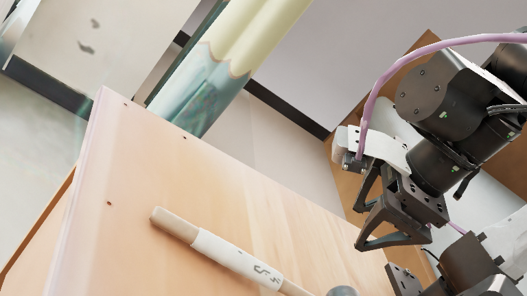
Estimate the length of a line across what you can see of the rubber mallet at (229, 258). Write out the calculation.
True span ≈ 2.5 cm
Edge pixels: (225, 266), (236, 247)
Span in pixels = sqrt((236 - 225)^2 + (266 - 247)^2) = 22 px
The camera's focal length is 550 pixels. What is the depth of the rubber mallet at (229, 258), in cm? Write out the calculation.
Depth = focal length * true span / span in pixels = 550 * 2.5 / 22 = 62.5 cm
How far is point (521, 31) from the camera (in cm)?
51.1
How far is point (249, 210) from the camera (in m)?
0.769
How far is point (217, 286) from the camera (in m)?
0.601
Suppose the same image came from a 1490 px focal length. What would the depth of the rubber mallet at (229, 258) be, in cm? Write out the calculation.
Depth = focal length * true span / span in pixels = 1490 * 2.5 / 22 = 169.3 cm
